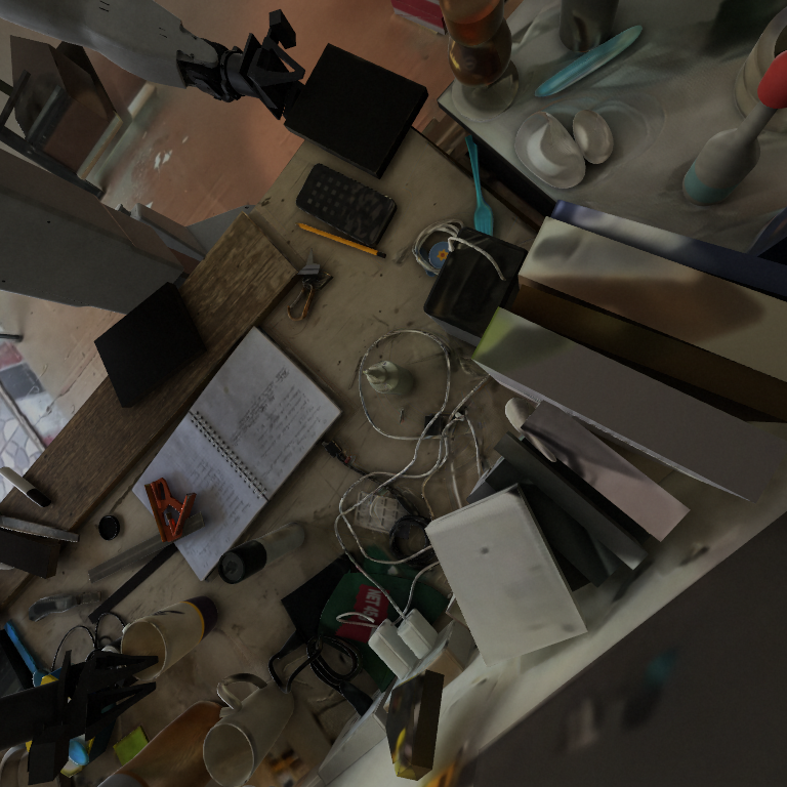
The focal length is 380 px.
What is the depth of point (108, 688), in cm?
68.8
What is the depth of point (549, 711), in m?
0.293
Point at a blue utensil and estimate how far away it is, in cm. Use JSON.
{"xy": [564, 79], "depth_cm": 48.3}
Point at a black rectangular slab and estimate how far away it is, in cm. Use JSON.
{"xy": [357, 102], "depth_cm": 60.9}
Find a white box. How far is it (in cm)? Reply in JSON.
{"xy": [467, 541], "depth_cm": 36.7}
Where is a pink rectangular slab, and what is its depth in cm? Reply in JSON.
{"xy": [546, 432], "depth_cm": 32.6}
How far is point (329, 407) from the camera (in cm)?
60.1
